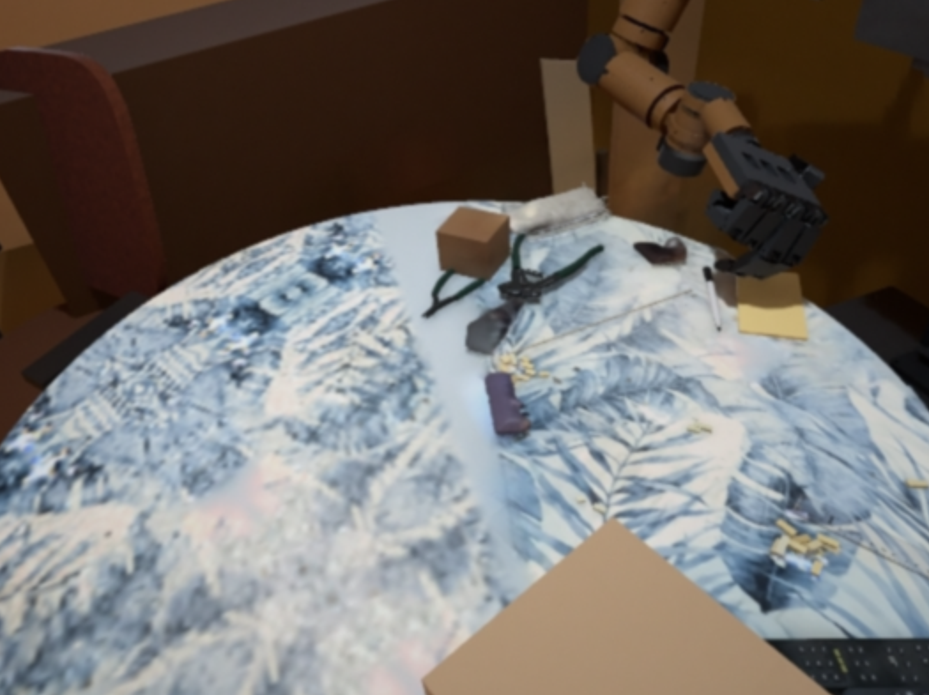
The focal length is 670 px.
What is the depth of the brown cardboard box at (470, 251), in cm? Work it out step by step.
Physical size ~ 11.0 cm
Endpoints: (466, 275), (479, 210)
Apparent size = sqrt((479 - 466)**2 + (275 - 210)**2) = 66 px
Distance from the camera = focal length * physical size / apparent size = 670 * 11.0 / 66 = 111.7 cm
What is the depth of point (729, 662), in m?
0.49
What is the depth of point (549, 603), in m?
0.54
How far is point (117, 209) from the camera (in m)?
1.43
